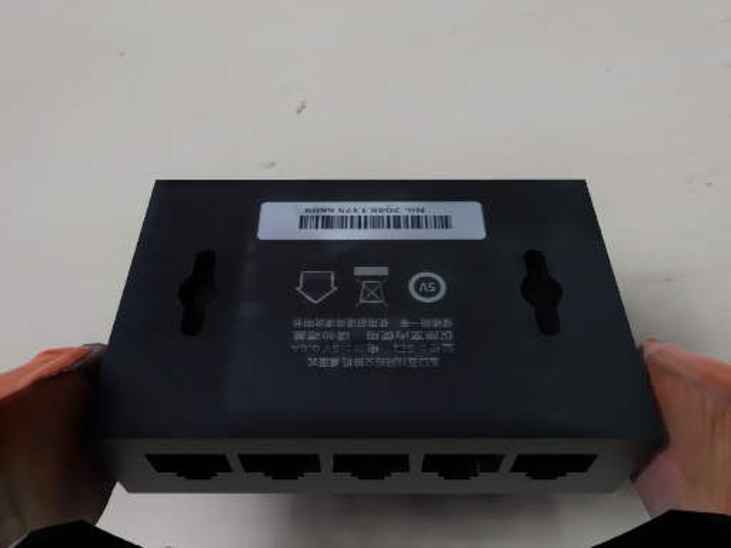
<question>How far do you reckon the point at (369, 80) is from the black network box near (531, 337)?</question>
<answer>146 millimeters.</answer>
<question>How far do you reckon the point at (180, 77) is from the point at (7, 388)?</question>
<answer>172 millimeters.</answer>
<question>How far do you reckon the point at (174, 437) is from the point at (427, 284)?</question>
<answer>46 millimeters.</answer>
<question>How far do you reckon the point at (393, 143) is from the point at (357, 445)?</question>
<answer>129 millimeters.</answer>
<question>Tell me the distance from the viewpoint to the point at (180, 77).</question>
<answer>227 millimeters.</answer>
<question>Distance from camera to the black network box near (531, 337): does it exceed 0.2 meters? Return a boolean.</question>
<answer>False</answer>
